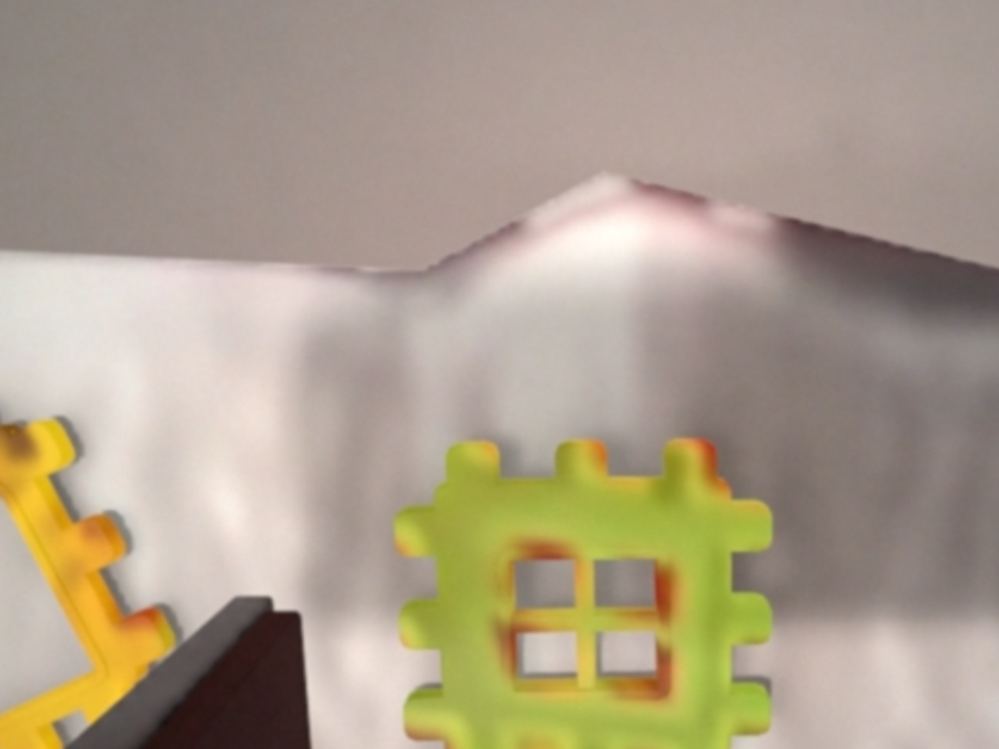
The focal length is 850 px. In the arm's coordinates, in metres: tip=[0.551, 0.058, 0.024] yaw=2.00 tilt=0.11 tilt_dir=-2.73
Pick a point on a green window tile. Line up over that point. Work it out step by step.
Green window tile: pixel (467, 602)
Spot straight below the gripper: (636, 571)
Error right in the image ≈ -0.025 m
Error up in the image ≈ -0.003 m
Image right, in the arm's axes = (cos(yaw), sin(yaw)) = (cos(2.00), sin(2.00)) = (-0.416, 0.909)
Image up, in the arm's axes = (-sin(yaw), cos(yaw)) = (-0.909, -0.416)
Move = error right × image right + error up × image up = -0.025 × (-0.416, 0.909) + (-0.003) × (-0.909, -0.416) = (0.013, -0.021) m
New position = tip + move = (0.551, 0.058) + (0.013, -0.021) = (0.564, 0.037) m
Distance to move = √(0.013² + (-0.021)²) = 0.025 m
Lined up before the move (within 0.02 m)? 0.025 ≥ 0.02, so no
